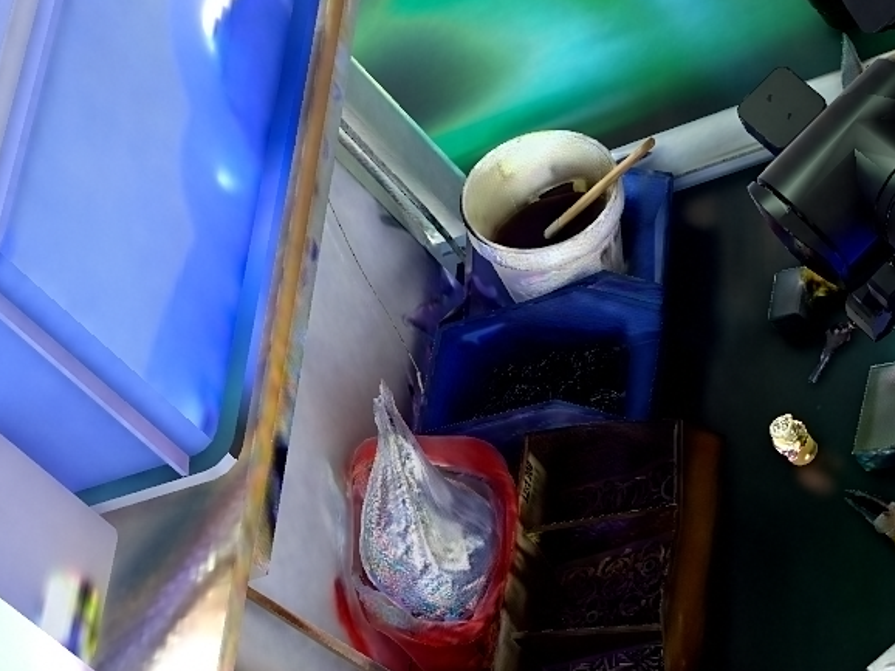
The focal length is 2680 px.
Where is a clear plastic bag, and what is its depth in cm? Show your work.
Location: (414, 555)
Edges: (361, 553), (446, 479)
Span in the image = √((446 - 361)² + (553 - 479)²) = 113 px
Physical span ≈ 8.7 cm
Distance = focal length × physical span / span in the image = 2680 × 8.7 / 113 = 206.3 cm
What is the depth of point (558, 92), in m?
2.43
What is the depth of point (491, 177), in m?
2.22
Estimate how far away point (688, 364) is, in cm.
213.4
